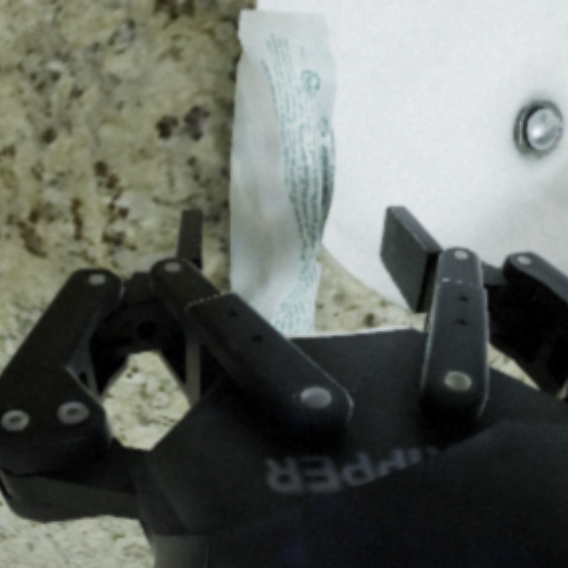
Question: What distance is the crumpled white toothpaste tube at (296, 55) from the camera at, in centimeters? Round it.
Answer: 15

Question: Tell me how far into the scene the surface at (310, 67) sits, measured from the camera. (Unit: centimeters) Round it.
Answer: 15

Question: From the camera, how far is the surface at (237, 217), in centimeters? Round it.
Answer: 18

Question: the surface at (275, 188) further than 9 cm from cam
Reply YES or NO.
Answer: YES

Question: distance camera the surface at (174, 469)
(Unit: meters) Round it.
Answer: 0.07

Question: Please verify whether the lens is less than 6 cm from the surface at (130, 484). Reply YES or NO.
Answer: NO

